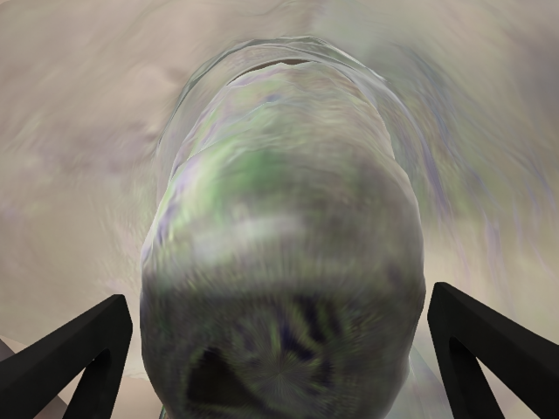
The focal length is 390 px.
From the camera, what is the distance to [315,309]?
79 millimetres

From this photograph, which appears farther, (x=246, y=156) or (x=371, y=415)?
(x=371, y=415)

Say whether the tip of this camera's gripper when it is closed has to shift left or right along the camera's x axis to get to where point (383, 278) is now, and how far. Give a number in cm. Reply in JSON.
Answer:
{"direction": "right", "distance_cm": 2.1}

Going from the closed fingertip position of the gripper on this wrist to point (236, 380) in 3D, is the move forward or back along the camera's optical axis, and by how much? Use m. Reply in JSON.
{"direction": "back", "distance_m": 0.024}

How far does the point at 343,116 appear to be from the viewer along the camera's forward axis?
90 mm

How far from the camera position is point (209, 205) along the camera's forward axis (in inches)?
2.76

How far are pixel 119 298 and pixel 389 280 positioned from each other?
0.073m

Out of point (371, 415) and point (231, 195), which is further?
point (371, 415)

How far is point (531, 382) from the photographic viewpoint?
2.68 inches

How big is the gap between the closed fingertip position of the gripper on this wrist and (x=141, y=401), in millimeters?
222

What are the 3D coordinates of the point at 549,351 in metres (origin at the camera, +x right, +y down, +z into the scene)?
(0.048, 0.025, 0.070)

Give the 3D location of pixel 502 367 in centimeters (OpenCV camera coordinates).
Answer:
(4.4, 3.1, 7.6)

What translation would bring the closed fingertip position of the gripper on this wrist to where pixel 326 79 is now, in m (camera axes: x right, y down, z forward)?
(0.015, -0.067, 0.007)

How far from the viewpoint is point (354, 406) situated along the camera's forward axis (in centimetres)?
9.8

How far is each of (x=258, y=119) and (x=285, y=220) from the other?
28mm

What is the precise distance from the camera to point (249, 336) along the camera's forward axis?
0.267 ft

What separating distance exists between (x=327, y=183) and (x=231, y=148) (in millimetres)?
20

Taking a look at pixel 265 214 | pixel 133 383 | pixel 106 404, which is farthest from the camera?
pixel 133 383

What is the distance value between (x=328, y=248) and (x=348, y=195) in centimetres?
1.0

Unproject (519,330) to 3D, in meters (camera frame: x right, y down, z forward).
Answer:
(0.048, 0.024, 0.078)

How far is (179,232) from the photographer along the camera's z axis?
0.071 metres

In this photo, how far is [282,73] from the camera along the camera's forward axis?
0.126 meters

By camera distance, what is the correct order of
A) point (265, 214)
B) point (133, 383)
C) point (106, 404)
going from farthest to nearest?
1. point (133, 383)
2. point (106, 404)
3. point (265, 214)

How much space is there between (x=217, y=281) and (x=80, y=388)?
0.179 ft

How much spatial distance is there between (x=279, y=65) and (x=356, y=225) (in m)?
0.081

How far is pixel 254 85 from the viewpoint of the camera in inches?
4.62
